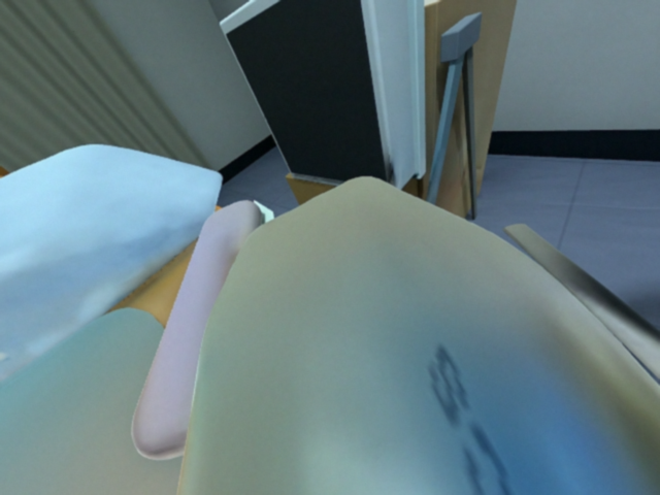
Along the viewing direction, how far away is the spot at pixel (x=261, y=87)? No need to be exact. 53 centimetres
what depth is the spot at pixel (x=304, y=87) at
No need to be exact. 45 centimetres
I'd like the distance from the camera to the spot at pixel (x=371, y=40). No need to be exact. 33 centimetres
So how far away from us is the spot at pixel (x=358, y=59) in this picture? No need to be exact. 35 centimetres
